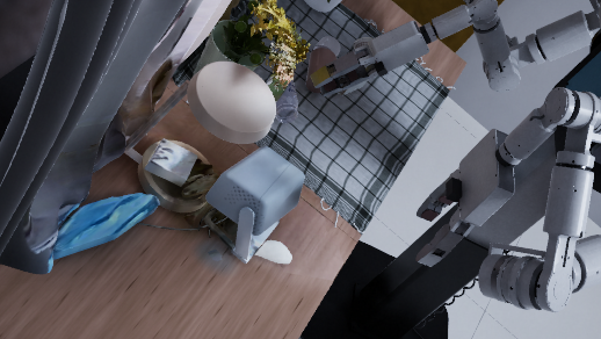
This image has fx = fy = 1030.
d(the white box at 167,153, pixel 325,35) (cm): 83
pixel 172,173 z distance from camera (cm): 228
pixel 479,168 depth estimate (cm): 197
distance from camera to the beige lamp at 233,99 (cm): 218
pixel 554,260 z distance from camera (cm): 181
